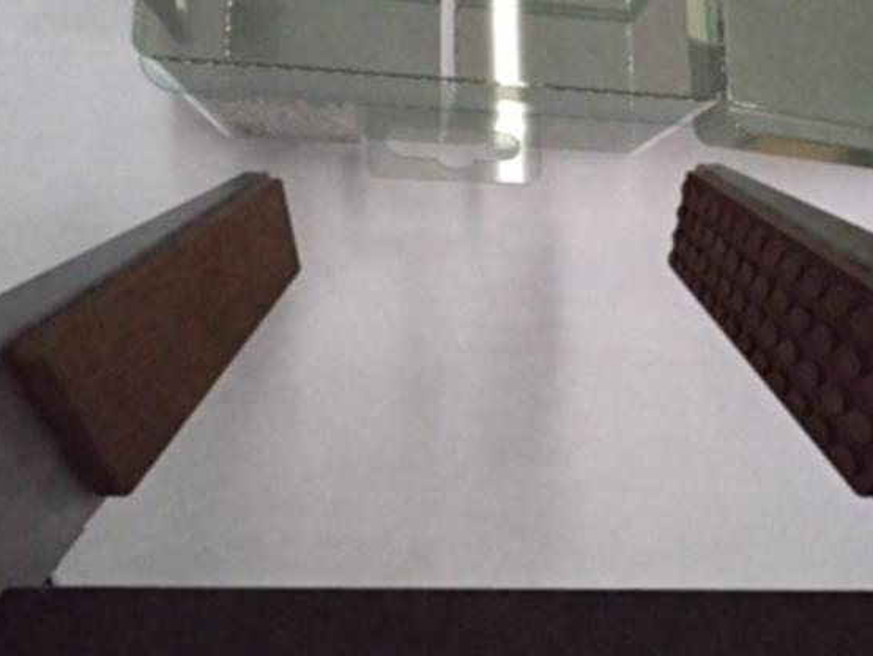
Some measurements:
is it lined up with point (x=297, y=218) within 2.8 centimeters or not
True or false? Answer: False.
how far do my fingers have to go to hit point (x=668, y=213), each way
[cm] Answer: 6.2 centimeters to the right, 1.9 centimeters down and 4.4 centimeters forward.
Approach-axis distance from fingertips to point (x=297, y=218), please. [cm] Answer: 2.5 centimeters along the approach axis.
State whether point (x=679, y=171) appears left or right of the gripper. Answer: For point (x=679, y=171), it's right.
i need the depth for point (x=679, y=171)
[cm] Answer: Somewhere near 15.1 centimeters.
